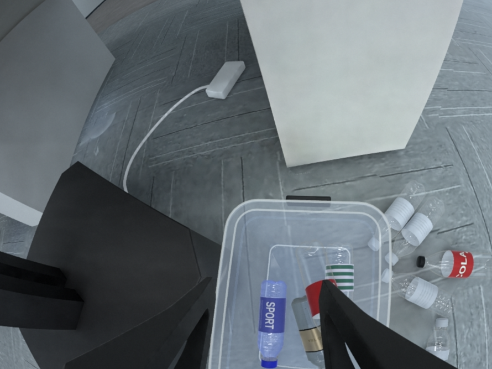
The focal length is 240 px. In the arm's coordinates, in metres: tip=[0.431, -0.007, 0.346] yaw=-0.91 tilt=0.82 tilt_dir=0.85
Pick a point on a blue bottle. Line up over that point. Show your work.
Blue bottle: pixel (271, 327)
Where the gripper would land: (305, 289)
Error right in the image: about -0.073 m
Error up in the image: about -0.086 m
Image right, in the arm's axes = (cos(yaw), sin(yaw)) = (cos(-0.91), sin(-0.91)) = (0.614, -0.790)
Image up, in the arm's axes = (-sin(yaw), cos(yaw)) = (0.790, 0.614)
Move = error right * image right + error up * image up = -0.073 * (0.614, -0.790) + (-0.086) * (0.790, 0.614) = (-0.113, 0.005) m
New position = tip + move = (0.431, -0.007) + (-0.113, 0.005) = (0.318, -0.002) m
Length of the move = sqrt((-0.113)^2 + 0.005^2) = 0.113 m
Already lined up (within 0.02 m)? 0.113 >= 0.02, so no
